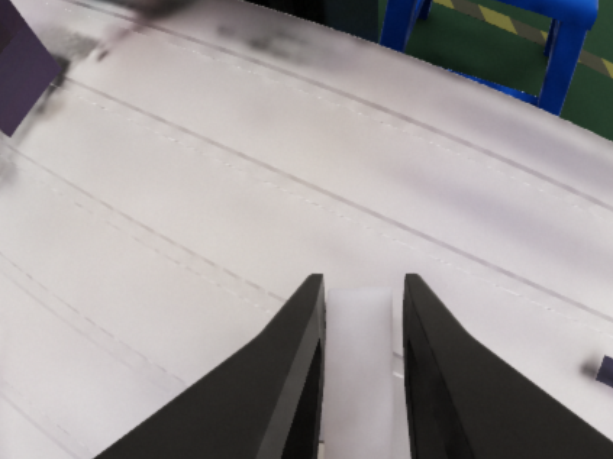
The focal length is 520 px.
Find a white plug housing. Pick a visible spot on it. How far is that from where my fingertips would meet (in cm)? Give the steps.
Where the fingertips would meet: pixel (364, 294), depth ≈ 11.8 cm
White plug housing: pixel (363, 391), depth ≈ 10.5 cm
Ahead = object depth - fingertip depth = 10.5 - 11.8 = -1.3 cm
Right of the fingertips ≈ 0.0 cm
Down from the fingertips ≈ 1.9 cm
Distance = sqrt(ahead^2 + right^2 + down^2) = sqrt((-1.3)^2 + 0.0^2 + 1.9^2) = 2.3 cm
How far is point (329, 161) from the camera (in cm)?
16.7
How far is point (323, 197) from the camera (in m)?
0.16
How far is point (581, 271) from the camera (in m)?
0.15
